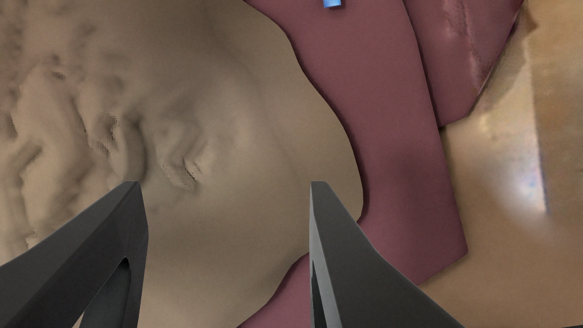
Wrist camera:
The point at (87, 310) and the point at (157, 80) differ in depth, and the closer of them is the point at (87, 310).
The point at (344, 134) and the point at (87, 310) are 18 centimetres apart.
Taking depth into account, the point at (76, 277) and the point at (157, 80) are 16 centimetres apart.
Relative to the camera, the point at (391, 42) sits at a depth of 28 centimetres.
Of the point at (76, 277) and the point at (183, 169), the more remote from the camera is the point at (183, 169).
